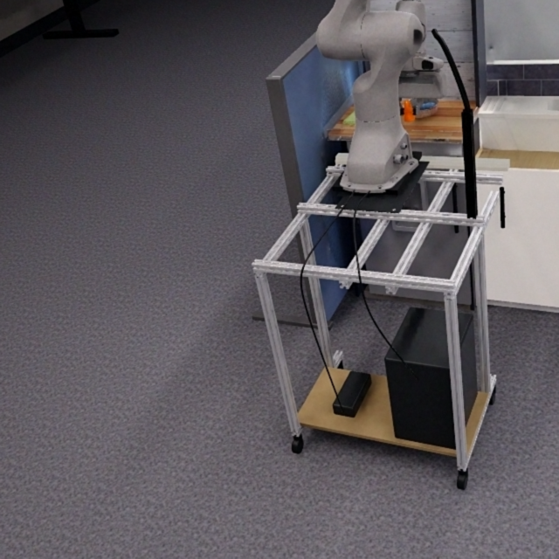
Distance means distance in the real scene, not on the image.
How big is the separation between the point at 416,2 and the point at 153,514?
148.1 cm

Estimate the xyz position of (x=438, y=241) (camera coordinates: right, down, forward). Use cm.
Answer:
(47.3, -11.3, 241.1)

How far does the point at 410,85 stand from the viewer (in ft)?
7.20

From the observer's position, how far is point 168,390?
97.02 inches

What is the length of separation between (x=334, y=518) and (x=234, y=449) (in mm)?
374

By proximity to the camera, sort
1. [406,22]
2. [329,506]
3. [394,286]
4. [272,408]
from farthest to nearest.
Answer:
[272,408] > [329,506] > [406,22] > [394,286]

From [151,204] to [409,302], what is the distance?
1.37 m

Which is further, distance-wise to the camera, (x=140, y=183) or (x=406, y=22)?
(x=140, y=183)

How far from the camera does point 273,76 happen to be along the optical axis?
7.010 ft

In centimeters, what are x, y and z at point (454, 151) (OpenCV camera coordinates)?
(47.8, -34.9, 221.8)

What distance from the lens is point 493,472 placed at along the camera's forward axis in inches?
78.48

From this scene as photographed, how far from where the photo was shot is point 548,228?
2.28 metres

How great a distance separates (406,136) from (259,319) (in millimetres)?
892

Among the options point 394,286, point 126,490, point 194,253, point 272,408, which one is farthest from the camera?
point 194,253

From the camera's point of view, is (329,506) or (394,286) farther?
(329,506)

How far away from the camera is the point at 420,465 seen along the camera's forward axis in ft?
6.73

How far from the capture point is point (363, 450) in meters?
2.13

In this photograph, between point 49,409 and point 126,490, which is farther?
point 49,409

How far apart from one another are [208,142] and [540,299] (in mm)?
2018

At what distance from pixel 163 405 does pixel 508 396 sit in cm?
98.9

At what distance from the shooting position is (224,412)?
92.12 inches

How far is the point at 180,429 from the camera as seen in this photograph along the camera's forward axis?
7.597 feet

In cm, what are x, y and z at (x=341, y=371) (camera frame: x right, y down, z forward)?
(17.4, 25.7, 226.3)
